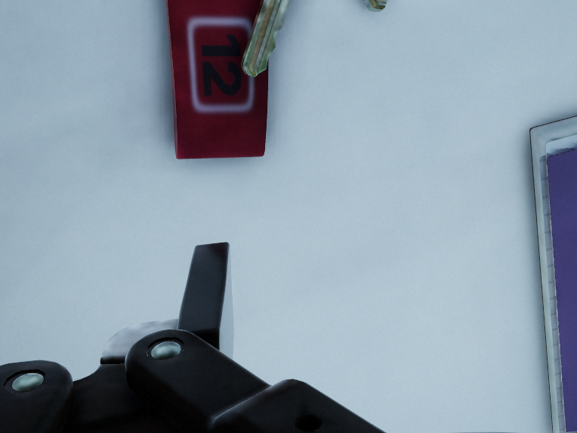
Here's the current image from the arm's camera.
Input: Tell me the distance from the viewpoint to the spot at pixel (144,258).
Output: 24.7 centimeters from the camera.
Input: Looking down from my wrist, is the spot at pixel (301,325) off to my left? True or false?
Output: true
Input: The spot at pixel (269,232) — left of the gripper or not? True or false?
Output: true
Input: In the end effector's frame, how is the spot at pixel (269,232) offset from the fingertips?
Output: Using the gripper's own axes, the move from the fingertips to the spot at pixel (269,232) is 3.4 centimeters to the left, 3.1 centimeters down and 8.1 centimeters forward.
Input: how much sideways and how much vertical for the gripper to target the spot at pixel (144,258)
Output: Shift it 7.6 centimeters to the left and 3.7 centimeters down.
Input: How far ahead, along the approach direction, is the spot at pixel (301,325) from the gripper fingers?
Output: Roughly 8.5 centimeters ahead of the tips.
